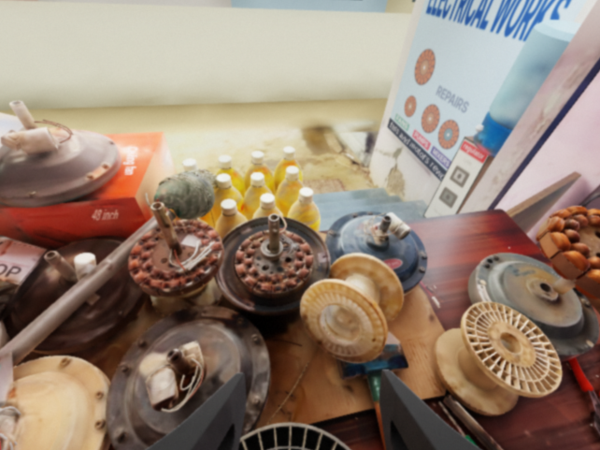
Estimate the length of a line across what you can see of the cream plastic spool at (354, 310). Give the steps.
Physical span ~ 15.0 cm
Endpoints: (319, 346), (394, 271)
Span in the image = sqrt((394 - 319)**2 + (346 - 271)**2) = 106 px
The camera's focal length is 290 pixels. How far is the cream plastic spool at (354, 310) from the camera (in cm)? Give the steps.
Distance from the camera = focal length * physical span / span in the image = 290 * 15.0 / 106 = 41.0 cm
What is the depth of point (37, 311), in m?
0.398
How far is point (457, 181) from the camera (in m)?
1.603
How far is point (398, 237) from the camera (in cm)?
48.0
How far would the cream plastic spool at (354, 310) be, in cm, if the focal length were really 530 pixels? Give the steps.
Distance from the camera = focal length * physical span / span in the image = 530 * 15.0 / 106 = 75.0 cm
